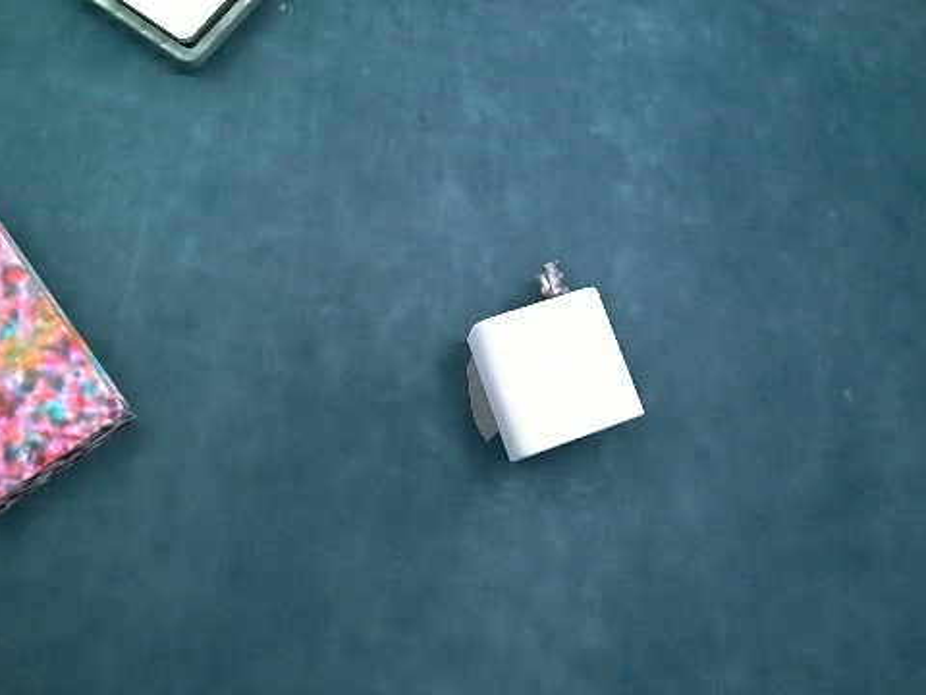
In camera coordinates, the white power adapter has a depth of 10.2 inches.
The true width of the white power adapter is 2.3 inches.
